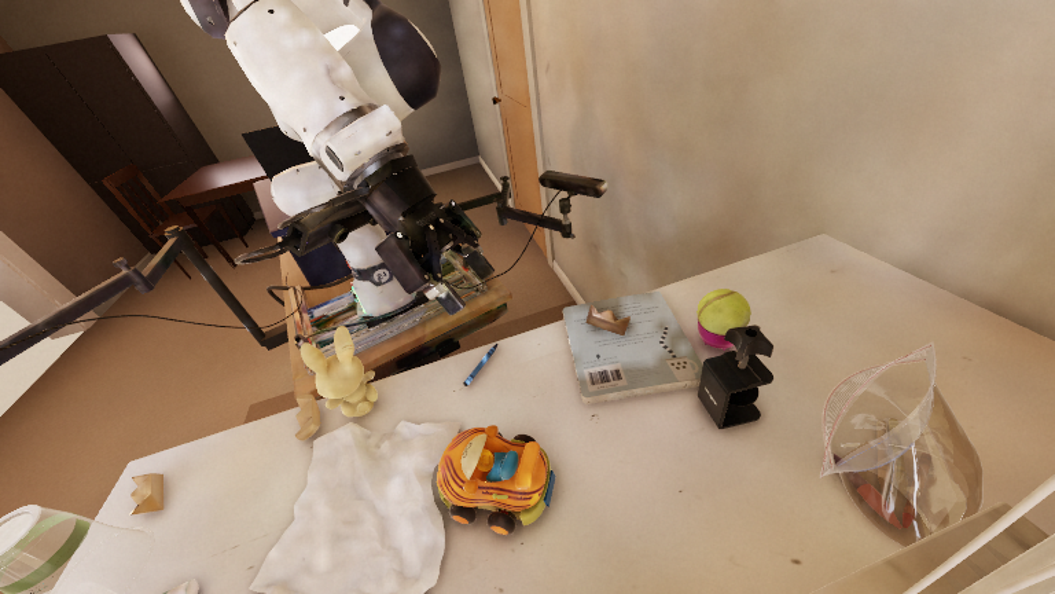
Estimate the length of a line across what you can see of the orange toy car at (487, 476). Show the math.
Physical size ≈ 12.1 cm
Opposite edges: (439, 463), (551, 494)
Size in pixels = √((551 − 439)² + (494 − 463)²) = 116 px
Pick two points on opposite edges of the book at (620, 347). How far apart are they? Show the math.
Physical size ≈ 16.0 cm
Opposite edges: (572, 356), (686, 337)
Size in pixels = √((686 − 572)² + (356 − 337)²) = 116 px
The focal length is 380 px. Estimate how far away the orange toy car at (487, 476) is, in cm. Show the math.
Depth = focal length × physical size / size in pixels = 380 × 12.1 / 116 = 39.6 cm
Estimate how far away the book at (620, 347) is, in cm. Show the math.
Depth = focal length × physical size / size in pixels = 380 × 16.0 / 116 = 52.4 cm
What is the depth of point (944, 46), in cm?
47.3
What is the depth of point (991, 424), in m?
0.387
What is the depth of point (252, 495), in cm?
45.8
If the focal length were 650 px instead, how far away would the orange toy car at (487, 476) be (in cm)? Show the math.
Depth = focal length × physical size / size in pixels = 650 × 12.1 / 116 = 67.8 cm
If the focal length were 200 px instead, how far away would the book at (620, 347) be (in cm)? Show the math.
Depth = focal length × physical size / size in pixels = 200 × 16.0 / 116 = 27.6 cm
